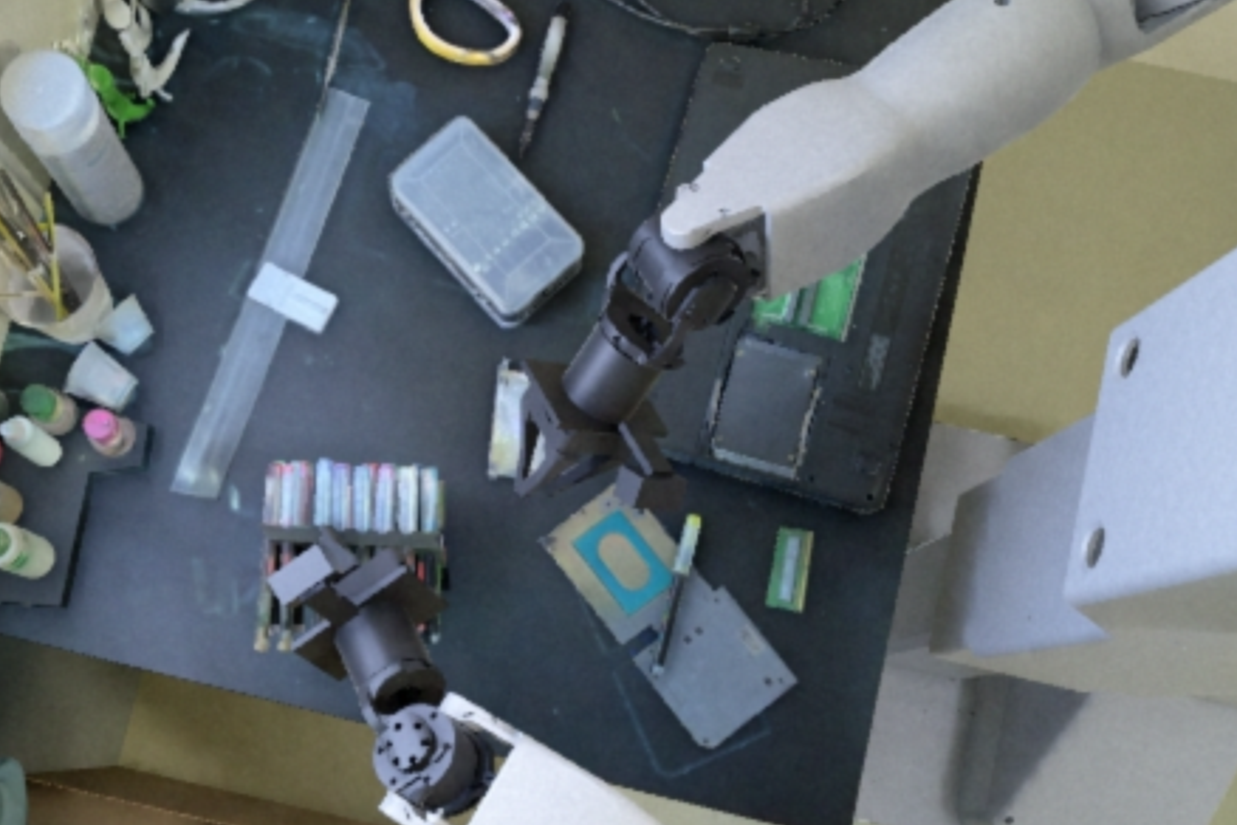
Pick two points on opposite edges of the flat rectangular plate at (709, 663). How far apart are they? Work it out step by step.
Actual span ≈ 10.4 cm
Endpoints: (675, 619), (752, 717)
Span in the image = √((752 − 675)² + (717 − 619)²) = 125 px
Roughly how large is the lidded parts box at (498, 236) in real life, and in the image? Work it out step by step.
Actual span ≈ 17.4 cm
Endpoints: (418, 147), (553, 296)
Span in the image = √((553 − 418)² + (296 − 147)²) = 201 px
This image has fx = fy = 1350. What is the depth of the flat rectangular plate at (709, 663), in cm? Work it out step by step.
Distance from the camera = focal length × actual span / span in the image = 1350 × 10.4 / 125 = 112.3 cm
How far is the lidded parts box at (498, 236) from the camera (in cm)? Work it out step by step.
Distance from the camera = focal length × actual span / span in the image = 1350 × 17.4 / 201 = 116.9 cm
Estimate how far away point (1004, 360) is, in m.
1.93
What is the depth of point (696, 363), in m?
1.16
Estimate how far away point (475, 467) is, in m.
1.17
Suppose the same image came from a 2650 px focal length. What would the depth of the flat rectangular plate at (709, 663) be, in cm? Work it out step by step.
Distance from the camera = focal length × actual span / span in the image = 2650 × 10.4 / 125 = 220.5 cm
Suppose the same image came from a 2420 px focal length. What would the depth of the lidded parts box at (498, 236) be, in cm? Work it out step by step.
Distance from the camera = focal length × actual span / span in the image = 2420 × 17.4 / 201 = 209.5 cm
